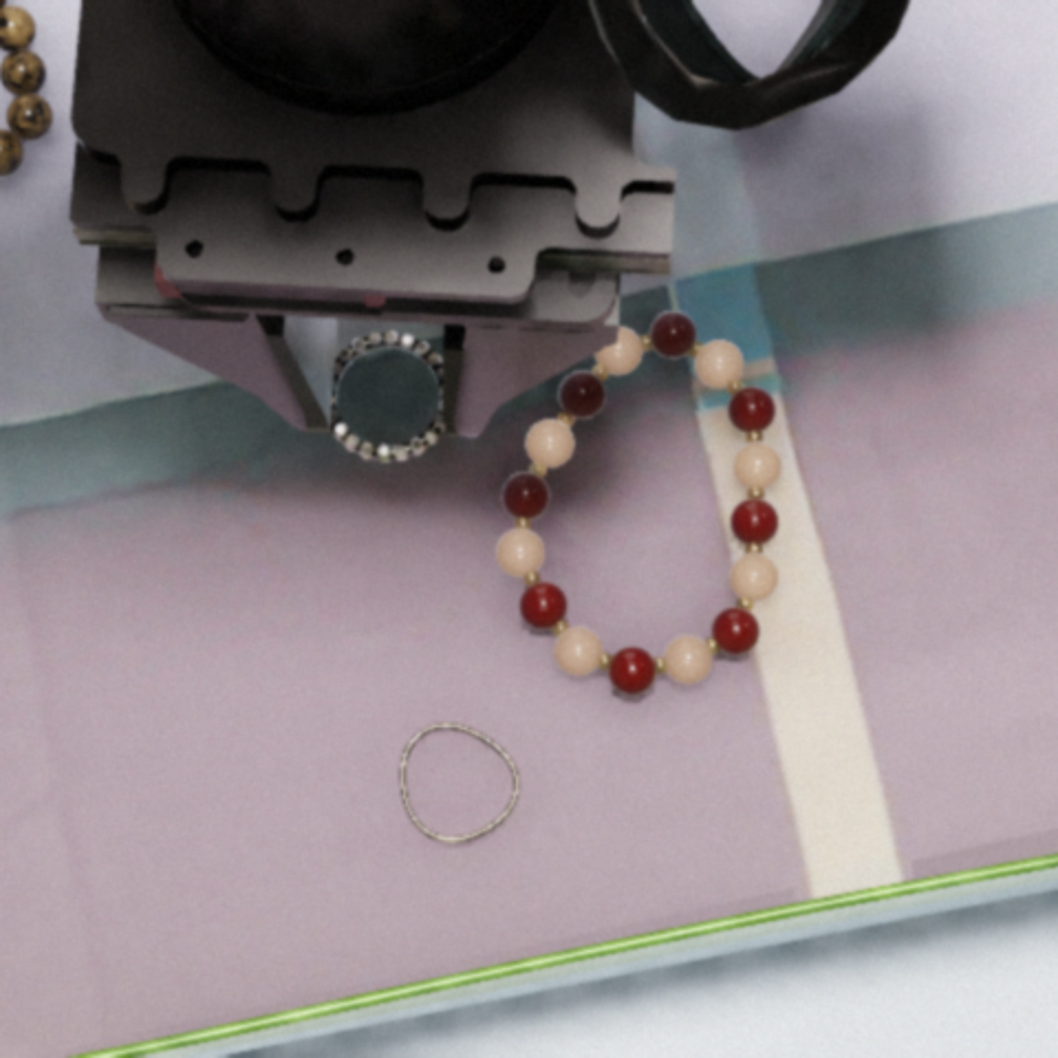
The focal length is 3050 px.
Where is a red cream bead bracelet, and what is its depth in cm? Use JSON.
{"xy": [761, 583], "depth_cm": 51.0}
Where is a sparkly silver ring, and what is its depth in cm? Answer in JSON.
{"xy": [417, 349], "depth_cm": 49.5}
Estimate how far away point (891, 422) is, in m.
0.523
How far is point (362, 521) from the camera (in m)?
0.521
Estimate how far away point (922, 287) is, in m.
0.527
